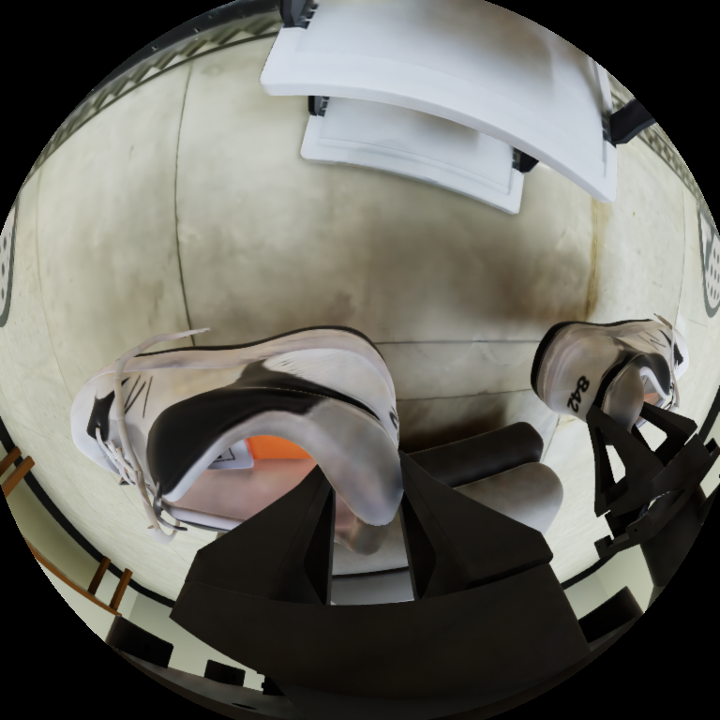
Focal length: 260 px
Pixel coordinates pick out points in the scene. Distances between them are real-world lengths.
[request] What's the as-the-crow-flies distance from pixel column 290, row 157 to pixel column 293, row 79? Answer in a sentence.
[reply] The distance of pixel column 290, row 157 from pixel column 293, row 79 is about 169 millimeters.
[request] In three-dimensional space, how far apart are pixel column 330, row 522 and pixel column 220, row 184? Answer in a sentence.
[reply] The distance from pixel column 330, row 522 to pixel column 220, row 184 is 349 millimeters.
[request] Which has the lower depth value, pixel column 290, row 157 or pixel column 86, row 337? Answer in a sentence.
[reply] Of pixel column 290, row 157 and pixel column 86, row 337, the shallower in depth is pixel column 290, row 157.
[request] Which object lies further away from the lens, pixel column 293, row 79 or pixel column 220, row 184? Answer in a sentence.
[reply] Between pixel column 293, row 79 and pixel column 220, row 184, the object deeper in the scene is pixel column 220, row 184.
[request] distance camera pixel column 330, row 522
Answer in a sentence.
[reply] The range from the camera to pixel column 330, row 522 is 86 millimeters.
[request] Pixel column 86, row 337 from pixel column 377, row 502, distance? Answer in a sentence.
[reply] The vector from pixel column 86, row 337 to pixel column 377, row 502 has a length of 571 millimeters.
[request] How far is pixel column 568, row 478 from me, looking through this camera? Answer in a sentence.
[reply] The camera sees pixel column 568, row 478 at a depth of 481 millimeters.
